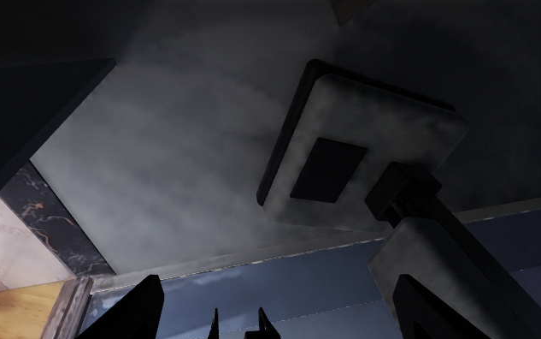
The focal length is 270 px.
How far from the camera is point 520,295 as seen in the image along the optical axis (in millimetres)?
490

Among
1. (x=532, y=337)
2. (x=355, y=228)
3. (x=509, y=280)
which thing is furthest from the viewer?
(x=355, y=228)

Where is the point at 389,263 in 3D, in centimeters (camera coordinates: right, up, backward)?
(24.3, -19.0, -54.2)

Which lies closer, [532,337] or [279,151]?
[532,337]

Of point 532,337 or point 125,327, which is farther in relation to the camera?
point 532,337

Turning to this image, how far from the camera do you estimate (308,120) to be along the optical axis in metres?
0.639

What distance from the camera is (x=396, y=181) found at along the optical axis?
0.708 metres

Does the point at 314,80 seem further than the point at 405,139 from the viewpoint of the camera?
No

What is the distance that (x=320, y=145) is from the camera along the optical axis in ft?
2.161

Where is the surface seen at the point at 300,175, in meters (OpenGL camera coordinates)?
(0.082, -0.014, -0.711)

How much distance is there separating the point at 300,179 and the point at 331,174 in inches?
3.37

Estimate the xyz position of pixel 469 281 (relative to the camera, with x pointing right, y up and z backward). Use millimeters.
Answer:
(318, -177, -424)

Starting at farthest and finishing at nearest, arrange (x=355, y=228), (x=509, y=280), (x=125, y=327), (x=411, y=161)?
(x=355, y=228), (x=411, y=161), (x=509, y=280), (x=125, y=327)

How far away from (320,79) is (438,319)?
1.955 ft

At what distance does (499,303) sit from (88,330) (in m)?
0.544

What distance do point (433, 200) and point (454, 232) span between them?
0.363 feet

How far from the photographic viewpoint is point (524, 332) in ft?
1.224

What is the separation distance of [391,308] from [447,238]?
0.570 feet

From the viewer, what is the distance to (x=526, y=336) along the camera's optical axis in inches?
14.54

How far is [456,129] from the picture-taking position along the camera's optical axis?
2.332 ft

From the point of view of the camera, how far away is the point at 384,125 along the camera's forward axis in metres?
0.661

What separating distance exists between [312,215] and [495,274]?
1.440 feet

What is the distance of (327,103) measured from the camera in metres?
0.603
